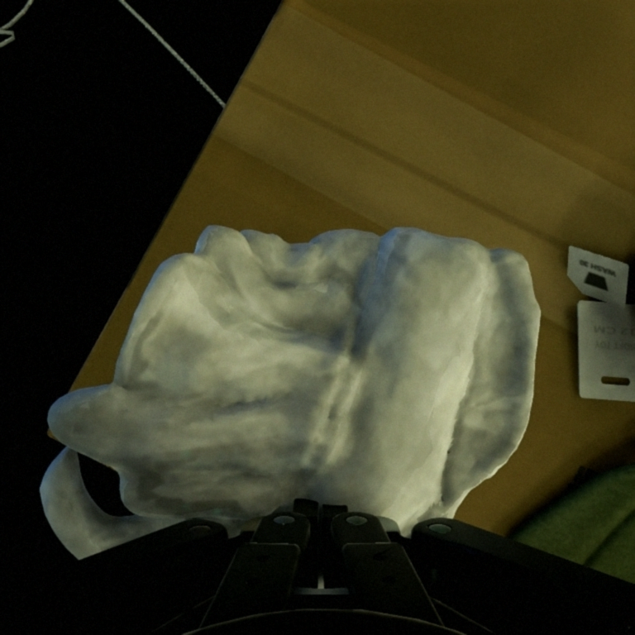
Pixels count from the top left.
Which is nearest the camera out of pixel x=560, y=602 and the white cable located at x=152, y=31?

That would be pixel x=560, y=602.

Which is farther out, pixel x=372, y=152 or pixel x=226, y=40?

It would be pixel x=226, y=40.

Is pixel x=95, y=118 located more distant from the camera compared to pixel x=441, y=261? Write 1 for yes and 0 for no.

1

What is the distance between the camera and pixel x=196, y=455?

The camera is 15.1 centimetres from pixel x=196, y=455.

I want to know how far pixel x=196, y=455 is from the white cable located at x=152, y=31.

Looks like 50.0 centimetres.

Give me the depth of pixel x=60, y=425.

Maybe 15.1 centimetres.

